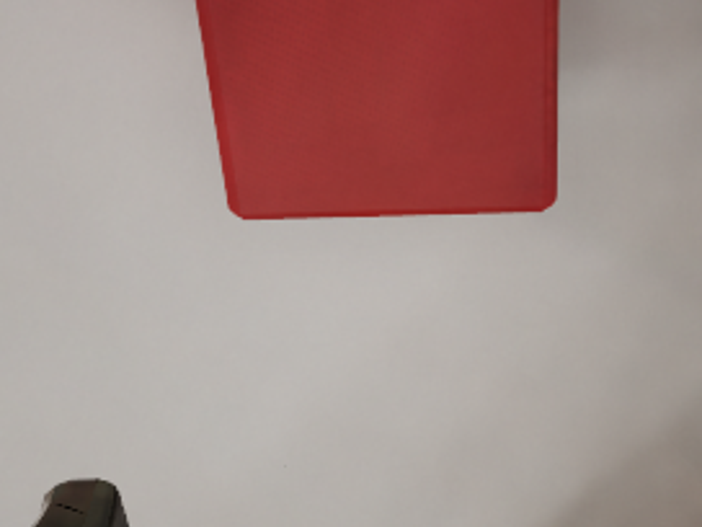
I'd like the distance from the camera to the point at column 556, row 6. roughly 16.4 cm
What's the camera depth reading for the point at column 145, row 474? roughly 28.3 cm
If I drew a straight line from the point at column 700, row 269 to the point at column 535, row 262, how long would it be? roughly 3.3 cm
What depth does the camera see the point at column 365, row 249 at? roughly 24.5 cm
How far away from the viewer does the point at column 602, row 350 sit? roughly 25.5 cm
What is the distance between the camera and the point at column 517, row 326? roughly 25.3 cm
